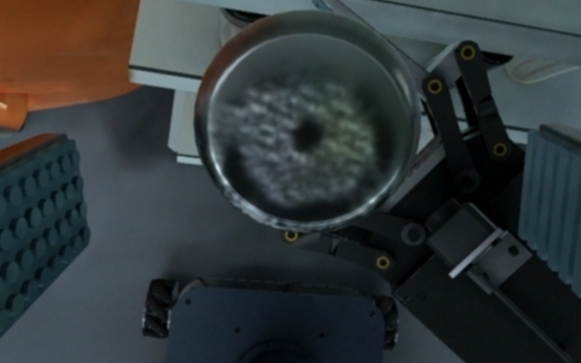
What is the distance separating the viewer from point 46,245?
8.8 centimetres

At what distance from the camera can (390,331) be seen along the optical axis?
1301mm

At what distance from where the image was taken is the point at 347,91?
131 millimetres

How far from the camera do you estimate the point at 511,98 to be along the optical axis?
2.585 feet

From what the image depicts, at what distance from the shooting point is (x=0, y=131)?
3.667 ft

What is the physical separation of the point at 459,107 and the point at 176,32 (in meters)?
0.440

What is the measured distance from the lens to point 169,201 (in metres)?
1.392

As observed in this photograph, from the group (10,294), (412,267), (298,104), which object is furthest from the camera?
(412,267)

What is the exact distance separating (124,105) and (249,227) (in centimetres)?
47.2

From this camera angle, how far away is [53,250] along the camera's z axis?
3.58 inches

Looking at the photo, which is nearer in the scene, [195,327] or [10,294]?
[10,294]

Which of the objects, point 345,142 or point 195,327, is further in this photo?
point 195,327

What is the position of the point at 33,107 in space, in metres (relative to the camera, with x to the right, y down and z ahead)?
(-0.632, -0.186, 1.283)

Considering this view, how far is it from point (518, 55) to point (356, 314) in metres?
0.856

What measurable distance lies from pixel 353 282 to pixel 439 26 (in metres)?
1.126

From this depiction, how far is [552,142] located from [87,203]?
1407mm

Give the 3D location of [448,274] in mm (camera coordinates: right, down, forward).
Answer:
(74, 43, 237)

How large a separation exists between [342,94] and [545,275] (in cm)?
15.8

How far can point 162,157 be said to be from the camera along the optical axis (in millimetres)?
1394

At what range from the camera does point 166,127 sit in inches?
55.04

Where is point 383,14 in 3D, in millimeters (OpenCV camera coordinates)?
(72, -130, 383)

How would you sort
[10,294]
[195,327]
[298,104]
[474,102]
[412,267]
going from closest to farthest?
[10,294] → [298,104] → [474,102] → [412,267] → [195,327]
